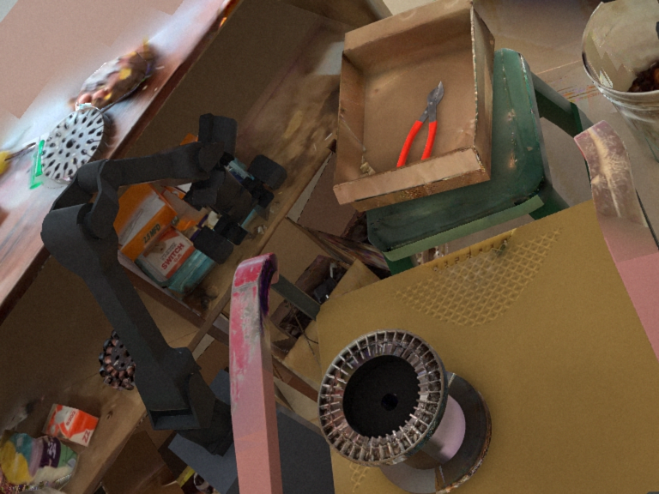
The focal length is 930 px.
Report the depth value at the slotted grey disc seen at (71,149).
Answer: Roughly 1.33 meters.
does point (181,360) exceed 0.6 meters in distance from the camera
Answer: yes
Please report the distance between the lens and the ribbed spool seen at (394,394).
Answer: 1.08 meters, roughly.
Say the depth of the open cardboard box seen at (414,63).
Answer: That's 1.48 meters.
Which is nearer to the camera, would you say: point (611,300) or the green stool seen at (516,146)?
Answer: point (611,300)
Quick check: how far is the green stool seen at (516,146) from the ribbed spool seen at (394,394)?
Answer: About 0.43 meters.
Estimate depth: the red handled cutting pliers seen at (432,99).
Answer: Close to 1.41 meters.
Tell me how far into the scene point (619,106) sits, measured from the camera.
Answer: I'd estimate 1.57 meters.
